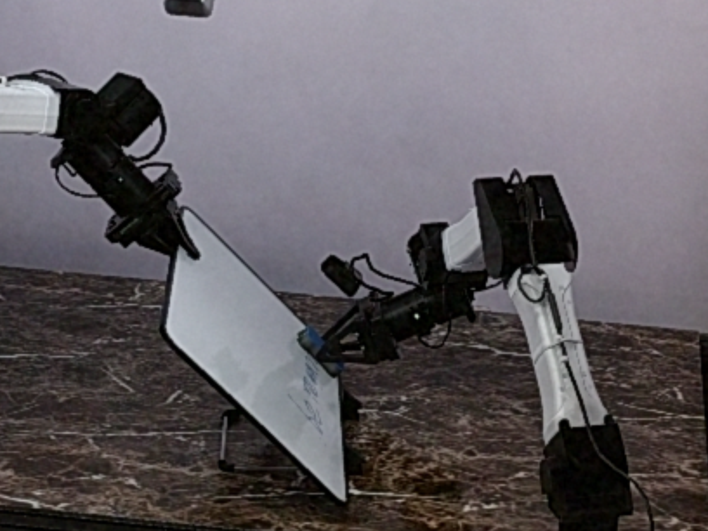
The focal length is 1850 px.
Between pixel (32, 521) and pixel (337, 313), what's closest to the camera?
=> pixel (32, 521)
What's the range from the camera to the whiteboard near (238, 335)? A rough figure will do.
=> roughly 2.2 metres
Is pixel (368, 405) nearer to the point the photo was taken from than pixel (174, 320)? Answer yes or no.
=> no
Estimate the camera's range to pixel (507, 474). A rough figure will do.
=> roughly 2.2 metres
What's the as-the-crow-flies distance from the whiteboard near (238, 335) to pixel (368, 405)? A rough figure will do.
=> roughly 0.3 metres
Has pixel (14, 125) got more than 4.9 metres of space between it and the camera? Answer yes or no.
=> no
